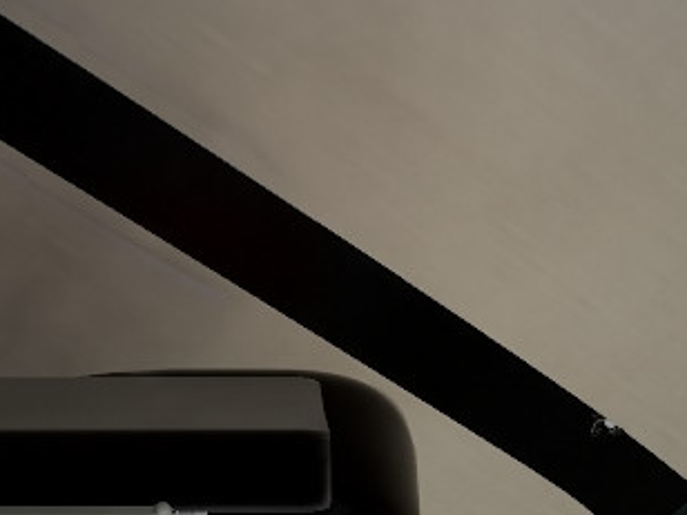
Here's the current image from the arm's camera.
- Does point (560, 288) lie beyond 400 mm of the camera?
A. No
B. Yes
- A
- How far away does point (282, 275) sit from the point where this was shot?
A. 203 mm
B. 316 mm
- A
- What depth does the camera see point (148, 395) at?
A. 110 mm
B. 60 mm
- A
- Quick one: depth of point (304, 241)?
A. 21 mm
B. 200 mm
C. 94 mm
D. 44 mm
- B
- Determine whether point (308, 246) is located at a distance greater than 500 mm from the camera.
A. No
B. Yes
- A
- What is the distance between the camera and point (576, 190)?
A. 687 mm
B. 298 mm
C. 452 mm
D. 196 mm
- D
